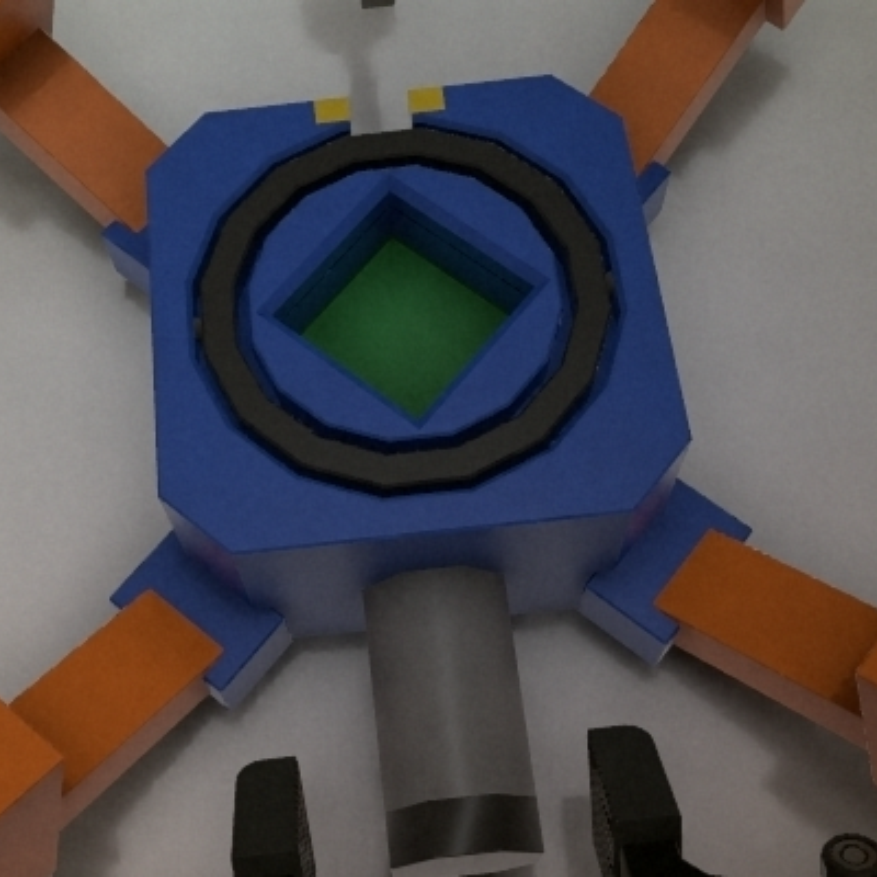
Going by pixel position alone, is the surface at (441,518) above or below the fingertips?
above
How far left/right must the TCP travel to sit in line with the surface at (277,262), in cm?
left by 2 centimeters
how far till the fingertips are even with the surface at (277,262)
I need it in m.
0.05 meters
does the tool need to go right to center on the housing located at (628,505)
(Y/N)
Y
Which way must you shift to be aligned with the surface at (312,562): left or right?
left
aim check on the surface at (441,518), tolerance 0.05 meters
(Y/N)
Y
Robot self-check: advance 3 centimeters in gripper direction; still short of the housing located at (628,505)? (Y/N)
N
